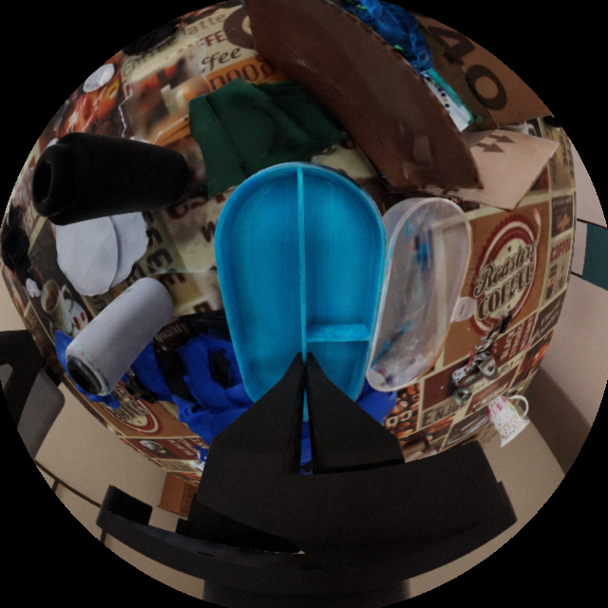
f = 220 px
Operator question: is the dark green cloth at (245, 146) to the gripper's left in this view? (yes/no)
Answer: Yes.
The dark green cloth at (245, 146): still ahead of the fingertips after they advance 100 mm in the direction they face? (yes/no)
Answer: No.
